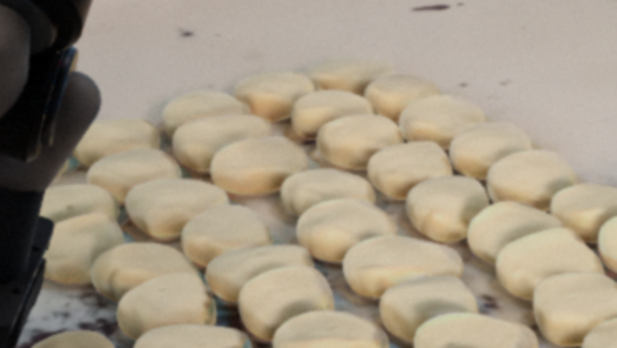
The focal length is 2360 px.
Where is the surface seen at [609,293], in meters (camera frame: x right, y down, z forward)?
(0.159, 0.063, 1.247)

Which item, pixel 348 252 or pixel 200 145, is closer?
pixel 348 252

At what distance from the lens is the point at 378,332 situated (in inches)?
48.36

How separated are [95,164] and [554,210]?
290mm

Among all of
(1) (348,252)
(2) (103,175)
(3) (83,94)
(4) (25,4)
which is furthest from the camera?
(2) (103,175)

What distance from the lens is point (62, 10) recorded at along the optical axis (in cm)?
89.1

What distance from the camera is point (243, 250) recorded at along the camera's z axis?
1328mm

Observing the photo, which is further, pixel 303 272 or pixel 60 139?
pixel 303 272

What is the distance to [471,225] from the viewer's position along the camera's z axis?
1.342 m

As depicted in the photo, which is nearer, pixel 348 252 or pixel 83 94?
pixel 83 94

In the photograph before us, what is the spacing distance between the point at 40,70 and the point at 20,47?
0.105 feet

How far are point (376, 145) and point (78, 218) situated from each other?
0.200 m

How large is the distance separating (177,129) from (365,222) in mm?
210

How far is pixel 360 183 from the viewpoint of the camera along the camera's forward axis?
139.7 centimetres

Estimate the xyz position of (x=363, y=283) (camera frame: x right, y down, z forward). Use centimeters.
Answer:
(3.0, 6.0, 129.9)

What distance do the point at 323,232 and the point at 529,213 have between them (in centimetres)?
11.8

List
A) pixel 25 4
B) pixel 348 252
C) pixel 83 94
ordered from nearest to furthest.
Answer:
pixel 25 4, pixel 83 94, pixel 348 252

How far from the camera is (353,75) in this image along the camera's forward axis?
155.9cm

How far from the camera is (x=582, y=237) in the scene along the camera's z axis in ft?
4.427

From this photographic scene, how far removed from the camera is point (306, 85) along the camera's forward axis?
1547mm

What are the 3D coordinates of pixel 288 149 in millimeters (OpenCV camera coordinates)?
(-12, -15, 1451)

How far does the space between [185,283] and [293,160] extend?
7.18 inches

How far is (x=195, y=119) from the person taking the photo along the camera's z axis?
4.965 ft
